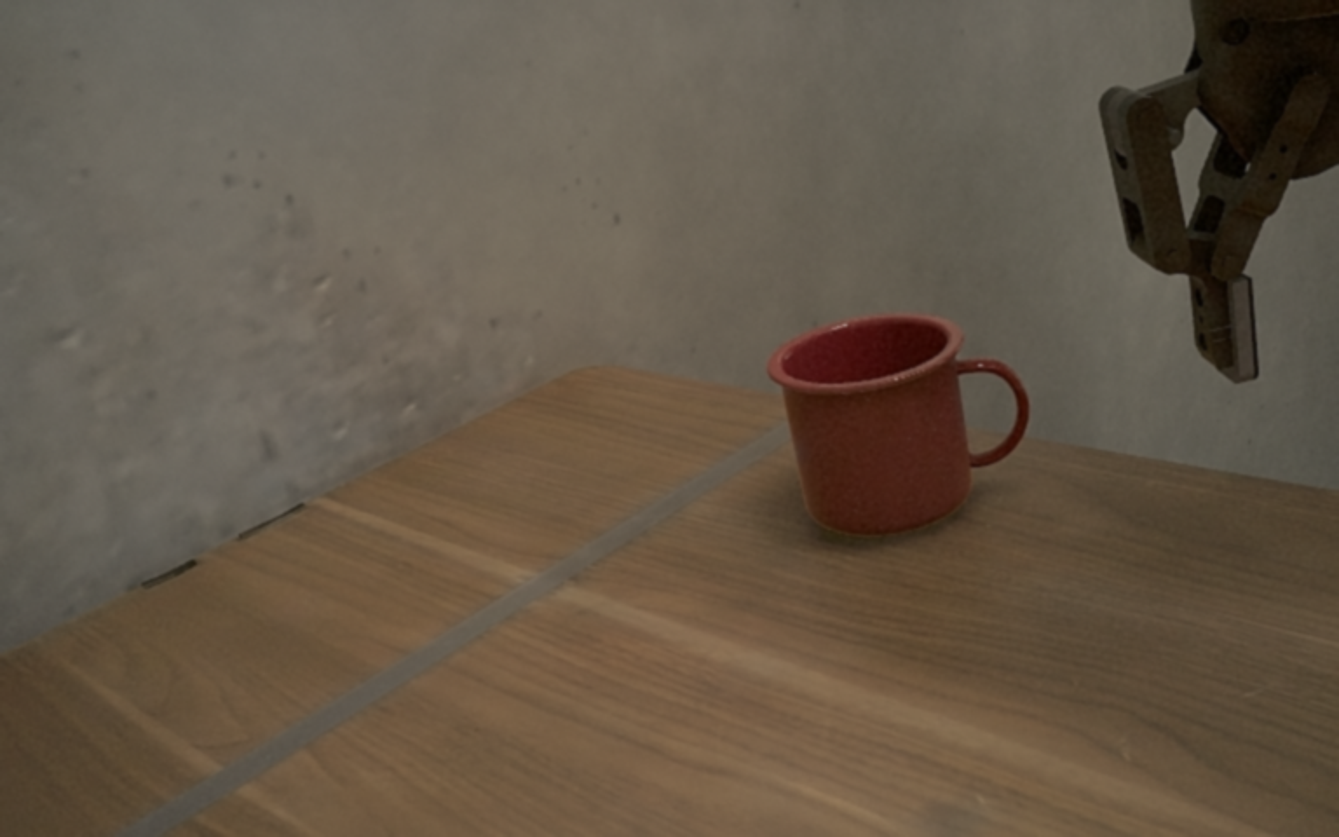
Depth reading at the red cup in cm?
71.5

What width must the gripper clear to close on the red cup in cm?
10.9

